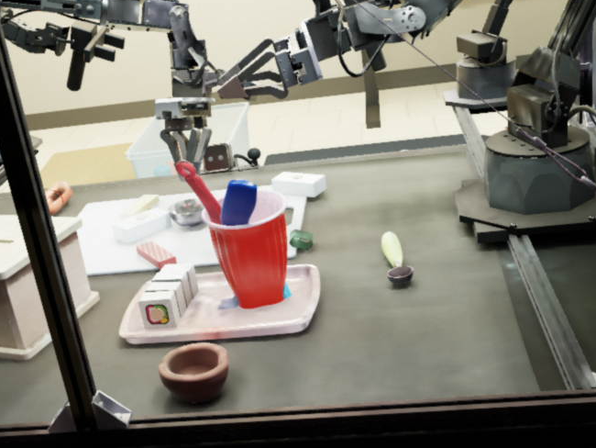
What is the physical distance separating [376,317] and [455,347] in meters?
0.106

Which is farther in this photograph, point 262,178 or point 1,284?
point 262,178

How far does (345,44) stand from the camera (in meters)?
0.993

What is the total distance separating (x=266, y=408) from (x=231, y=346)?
0.159 meters

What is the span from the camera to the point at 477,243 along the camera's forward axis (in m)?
1.073

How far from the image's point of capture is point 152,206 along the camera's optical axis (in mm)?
1329

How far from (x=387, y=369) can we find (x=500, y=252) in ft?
0.926

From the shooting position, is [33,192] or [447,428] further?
[447,428]

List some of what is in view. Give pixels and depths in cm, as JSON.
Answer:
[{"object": "red cup", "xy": [264, 264], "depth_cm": 94.5}, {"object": "pale pink tray", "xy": [262, 320], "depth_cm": 95.0}, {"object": "blue utensil", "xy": [234, 207], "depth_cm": 89.8}, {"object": "small reddish brown bowl", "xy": [204, 380], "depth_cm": 80.0}]

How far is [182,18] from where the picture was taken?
119.4cm

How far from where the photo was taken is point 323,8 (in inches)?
39.02

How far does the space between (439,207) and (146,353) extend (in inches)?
18.78

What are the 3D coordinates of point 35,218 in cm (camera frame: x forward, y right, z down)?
(68.7, -21.0, -0.4)

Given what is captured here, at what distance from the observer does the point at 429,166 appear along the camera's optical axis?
53.39 inches

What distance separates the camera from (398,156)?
4.668 ft

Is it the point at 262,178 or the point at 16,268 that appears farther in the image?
the point at 262,178

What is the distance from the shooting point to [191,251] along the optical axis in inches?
45.24

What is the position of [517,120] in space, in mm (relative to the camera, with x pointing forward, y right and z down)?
(1093, 272, -127)
